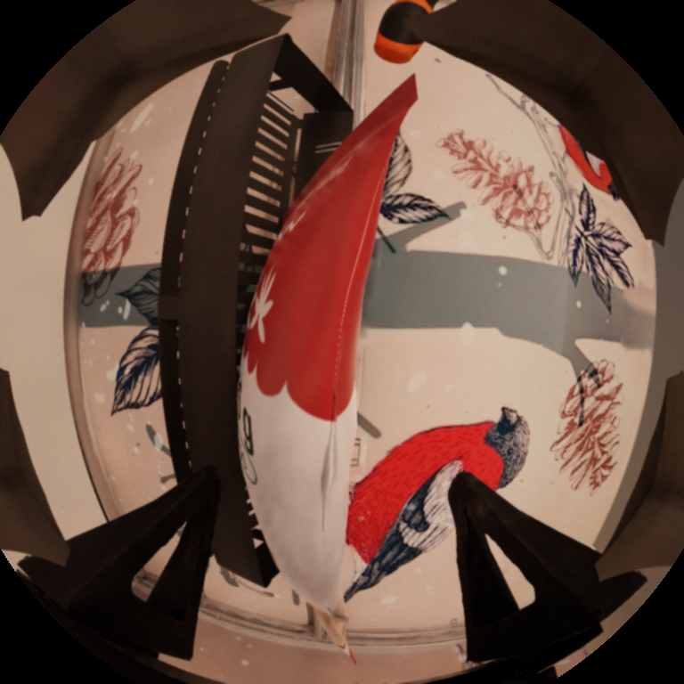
Estimate how far from the lens the black basket at pixel column 201, row 310 is.
1: 5.5 centimeters 2: 11.8 centimeters
2
How far into the scene is the point at column 223, row 261, counting from the camera?
1: 11.2 centimeters 2: 16.5 centimeters
1
Depth estimate for the point at column 613, row 342, please.
1: 13.6 centimeters 2: 7.1 centimeters 3: 25.9 centimeters
3
The point at column 333, row 377 closer than the point at column 557, row 226?
1: No 2: Yes
2
What is the distance between the camera and the point at column 226, row 332?
1: 24.0 centimeters 2: 11.4 centimeters
2
camera to the point at column 593, row 209 distance pls
1: 40.5 centimeters 2: 23.9 centimeters 3: 8.3 centimeters 4: 14.1 centimeters
2
